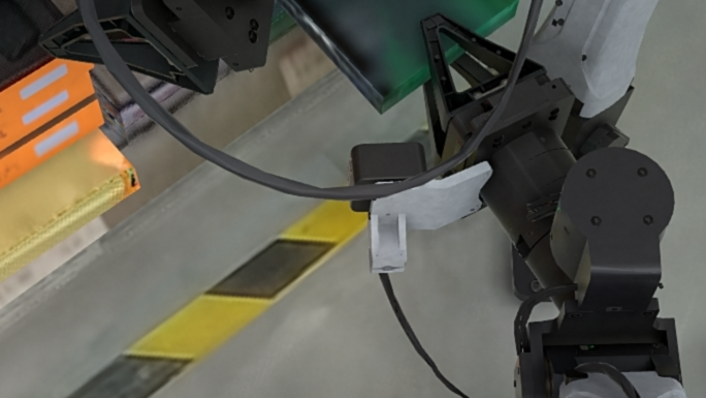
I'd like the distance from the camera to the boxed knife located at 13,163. Maybe 900 millimeters.
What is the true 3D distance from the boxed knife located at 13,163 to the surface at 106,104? Somewhere around 90 millimeters.
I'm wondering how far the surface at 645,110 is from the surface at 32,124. Best guess: 484 millimeters.
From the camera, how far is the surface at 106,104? Approximately 967 millimeters.
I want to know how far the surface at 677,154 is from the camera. That's 1124 millimeters.
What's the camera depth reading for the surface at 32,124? That's 890 millimeters.
